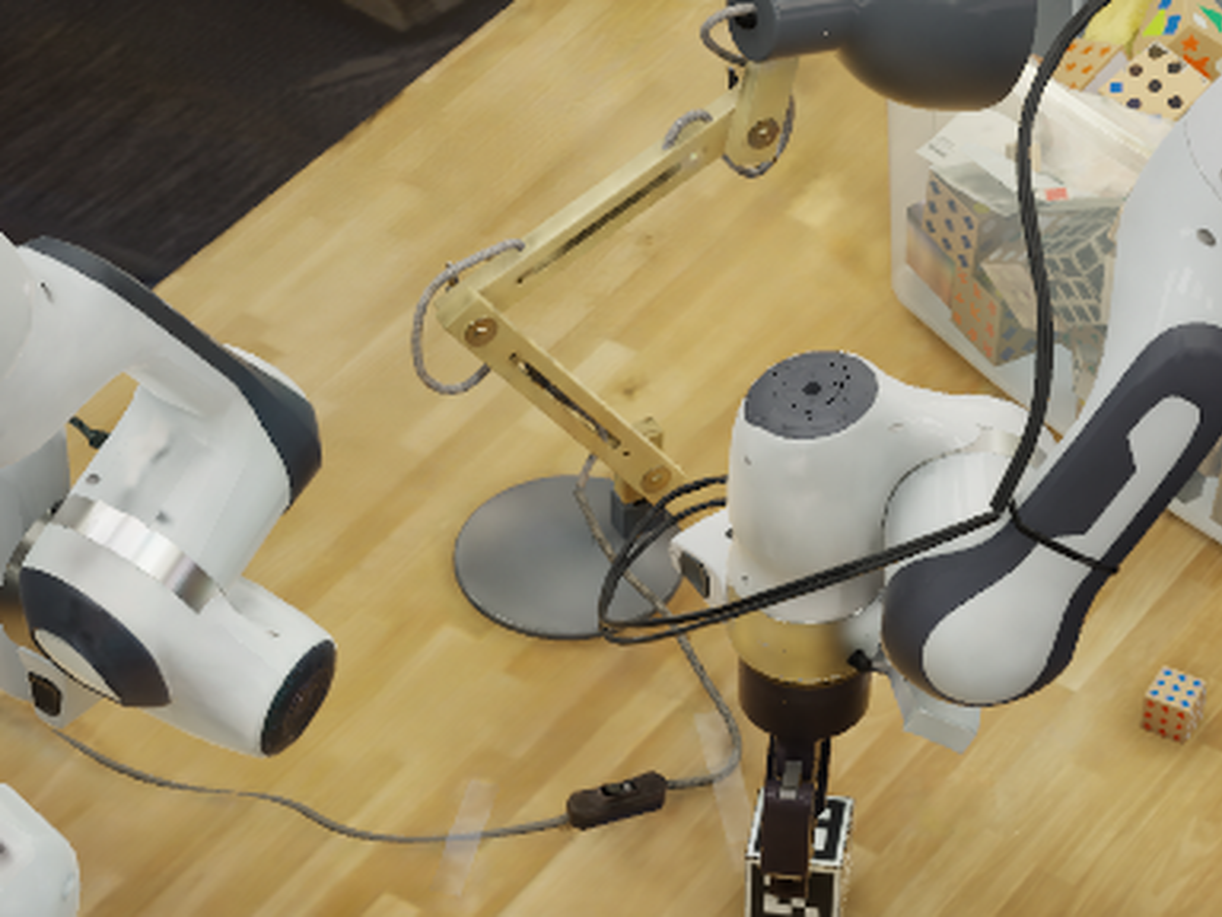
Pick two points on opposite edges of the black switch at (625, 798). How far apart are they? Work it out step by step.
Actual span ≈ 6.3 cm
Endpoints: (566, 814), (668, 787)
Span in pixels = sqrt((668 - 566)^2 + (814 - 787)^2) = 106 px
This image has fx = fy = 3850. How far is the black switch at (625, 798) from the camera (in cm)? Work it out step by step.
Depth = focal length * actual span / span in pixels = 3850 * 6.3 / 106 = 228.8 cm
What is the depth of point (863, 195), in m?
2.768
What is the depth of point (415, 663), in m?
2.407
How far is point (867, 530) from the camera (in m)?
2.031
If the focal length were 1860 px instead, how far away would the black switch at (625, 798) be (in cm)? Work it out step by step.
Depth = focal length * actual span / span in pixels = 1860 * 6.3 / 106 = 110.5 cm
